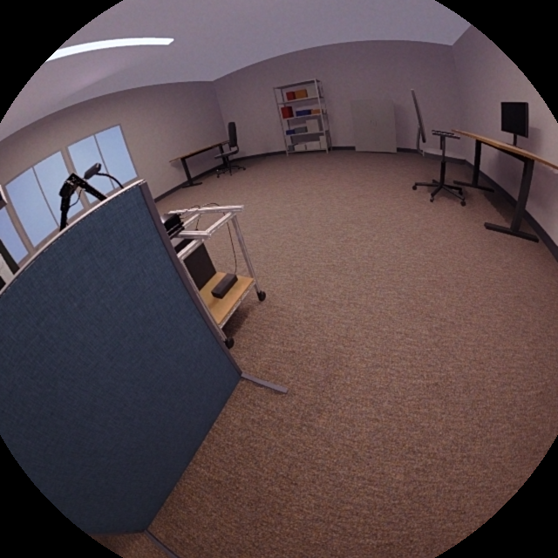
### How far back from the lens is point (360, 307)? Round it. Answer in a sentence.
The estimated depth of point (360, 307) from the camera is 98 cm.

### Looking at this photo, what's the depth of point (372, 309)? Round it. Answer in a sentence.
The camera is separated from point (372, 309) by 96 cm.

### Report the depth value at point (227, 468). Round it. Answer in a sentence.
Relative to the camera, point (227, 468) sits at a depth of 54 cm.

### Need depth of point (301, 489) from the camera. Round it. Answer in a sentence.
In this image, the depth of point (301, 489) is roughly 46 cm.

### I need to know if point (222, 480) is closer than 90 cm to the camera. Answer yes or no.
yes

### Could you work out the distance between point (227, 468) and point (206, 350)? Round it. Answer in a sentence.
Between point (227, 468) and point (206, 350), the distance is 44 cm.

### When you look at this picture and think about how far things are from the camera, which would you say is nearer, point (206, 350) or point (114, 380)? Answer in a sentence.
Between point (114, 380) and point (206, 350), the nearer to the camera turns out to be point (114, 380).

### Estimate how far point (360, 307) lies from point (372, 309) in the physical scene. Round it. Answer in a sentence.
Point (372, 309) and point (360, 307) sit about 6 cm from each other.

